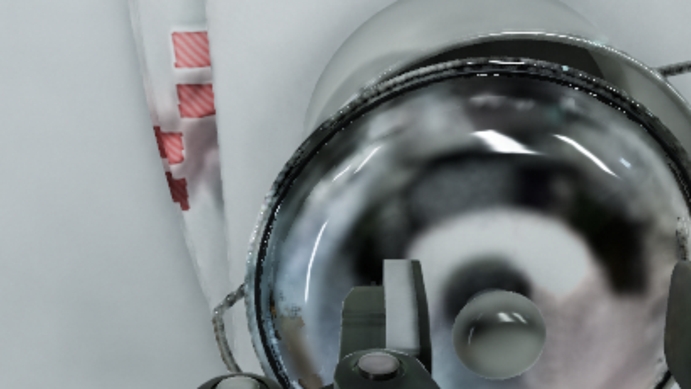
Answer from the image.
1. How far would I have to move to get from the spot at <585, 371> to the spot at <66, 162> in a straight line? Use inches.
About 6 inches apart.
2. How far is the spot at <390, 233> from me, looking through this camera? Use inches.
The spot at <390, 233> sits about 7 inches away.
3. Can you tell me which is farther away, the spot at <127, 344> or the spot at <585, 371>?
The spot at <127, 344> is more distant.
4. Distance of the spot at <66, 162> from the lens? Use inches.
The depth is 10 inches.
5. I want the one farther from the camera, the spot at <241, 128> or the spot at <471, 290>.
It would be the spot at <241, 128>.
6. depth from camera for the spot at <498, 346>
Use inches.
Depth: 6 inches.
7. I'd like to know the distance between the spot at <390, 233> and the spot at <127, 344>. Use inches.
My estimate is 6 inches.
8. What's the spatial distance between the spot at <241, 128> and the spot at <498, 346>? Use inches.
I get 4 inches.
